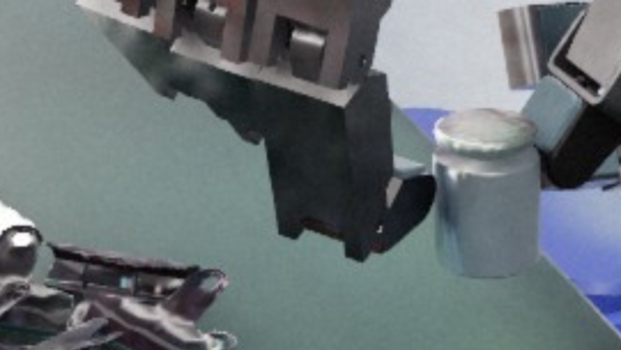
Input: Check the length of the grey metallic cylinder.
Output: 4.8 cm.
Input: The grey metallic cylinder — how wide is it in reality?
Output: 3.0 cm.
